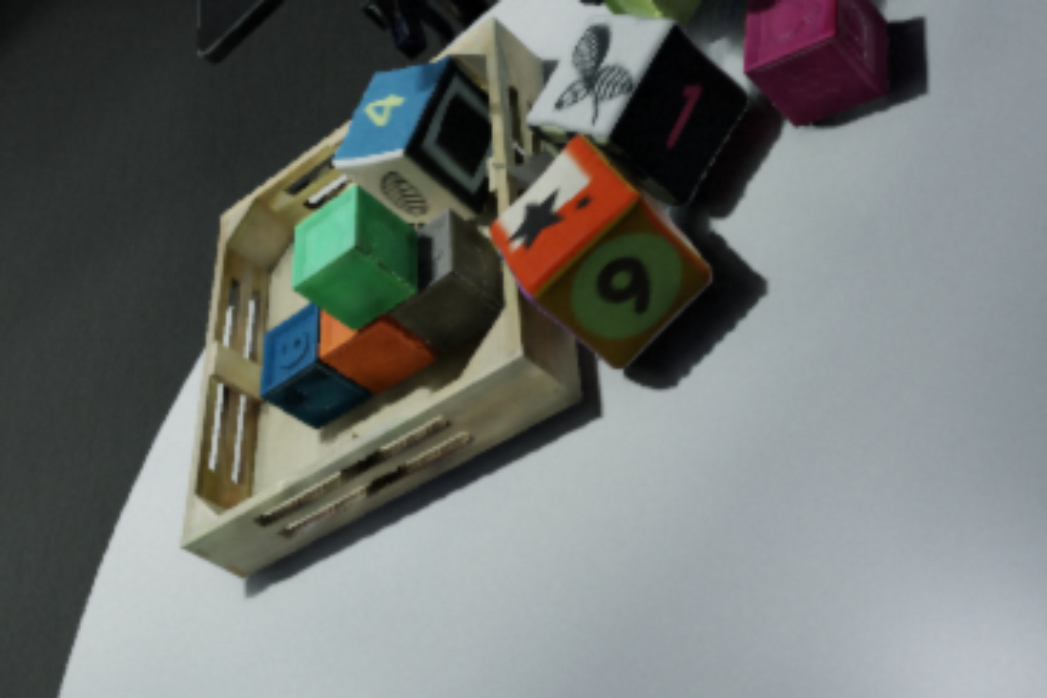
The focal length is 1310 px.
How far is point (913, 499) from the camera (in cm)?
55.2
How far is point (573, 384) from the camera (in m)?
0.721
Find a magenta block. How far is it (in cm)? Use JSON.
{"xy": [831, 18], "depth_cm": 65.8}
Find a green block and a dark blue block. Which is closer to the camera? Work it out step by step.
Green block: pixel (381, 256), depth: about 77.6 cm
Dark blue block: pixel (287, 350), depth: about 86.1 cm
Compare the depths: 77.6 < 86.1
Closer to the camera: green block
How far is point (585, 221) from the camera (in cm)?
66.2
